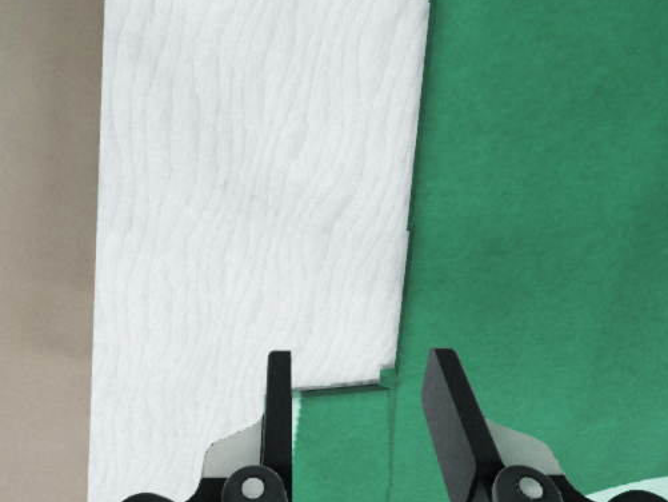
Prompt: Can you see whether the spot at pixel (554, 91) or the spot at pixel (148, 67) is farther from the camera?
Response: the spot at pixel (554, 91)

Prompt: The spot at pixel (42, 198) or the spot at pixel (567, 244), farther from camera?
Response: the spot at pixel (42, 198)

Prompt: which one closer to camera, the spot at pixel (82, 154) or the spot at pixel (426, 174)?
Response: the spot at pixel (426, 174)

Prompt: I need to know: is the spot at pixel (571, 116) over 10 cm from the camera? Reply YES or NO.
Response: YES

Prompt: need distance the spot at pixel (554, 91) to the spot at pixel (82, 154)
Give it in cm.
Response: around 20.0 cm

